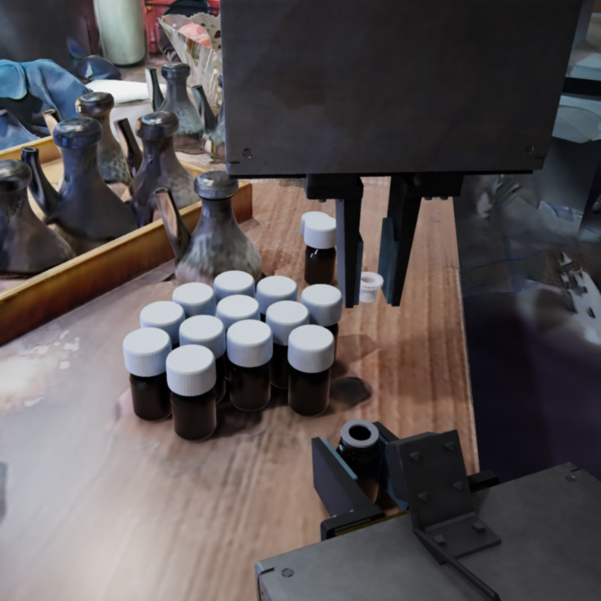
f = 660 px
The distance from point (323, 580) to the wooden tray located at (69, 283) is 32 centimeters.
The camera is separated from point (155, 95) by 80 centimeters.
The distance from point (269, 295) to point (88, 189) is 21 centimeters.
